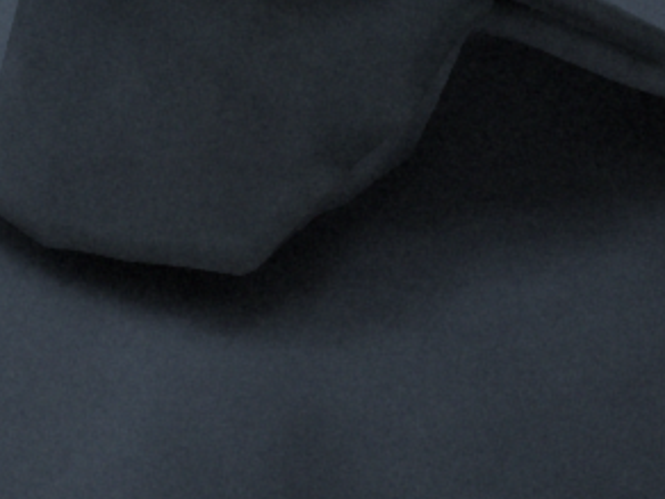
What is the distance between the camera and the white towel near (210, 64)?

About 13.2 cm.

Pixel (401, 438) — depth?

About 11.0 cm.

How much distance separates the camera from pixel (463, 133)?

About 17.6 cm.

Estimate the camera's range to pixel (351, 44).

About 13.0 cm.

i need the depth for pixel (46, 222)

About 14.2 cm.

